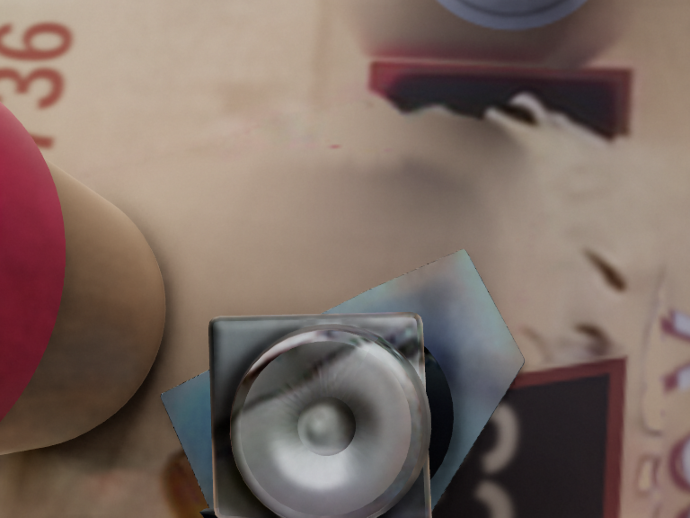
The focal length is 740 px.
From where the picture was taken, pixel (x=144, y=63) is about 211 millimeters away.
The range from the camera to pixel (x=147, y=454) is 191 millimeters.
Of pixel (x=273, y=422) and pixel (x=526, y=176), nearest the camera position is pixel (x=273, y=422).
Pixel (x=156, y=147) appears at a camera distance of 206 millimeters.
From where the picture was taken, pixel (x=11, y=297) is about 104 millimeters away.
